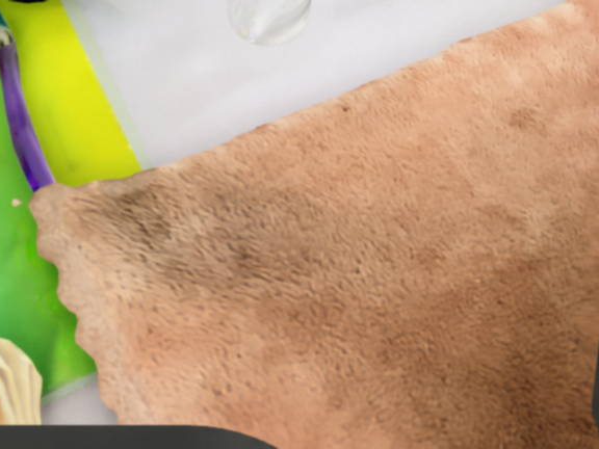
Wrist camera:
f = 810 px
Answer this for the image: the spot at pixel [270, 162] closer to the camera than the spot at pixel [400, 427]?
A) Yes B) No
B

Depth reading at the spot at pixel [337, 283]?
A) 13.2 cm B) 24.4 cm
B

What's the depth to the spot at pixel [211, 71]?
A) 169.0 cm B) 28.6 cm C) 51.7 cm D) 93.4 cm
B

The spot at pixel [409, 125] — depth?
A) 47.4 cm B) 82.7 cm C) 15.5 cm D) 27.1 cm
D

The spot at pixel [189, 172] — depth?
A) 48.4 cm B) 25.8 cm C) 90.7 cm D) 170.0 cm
B

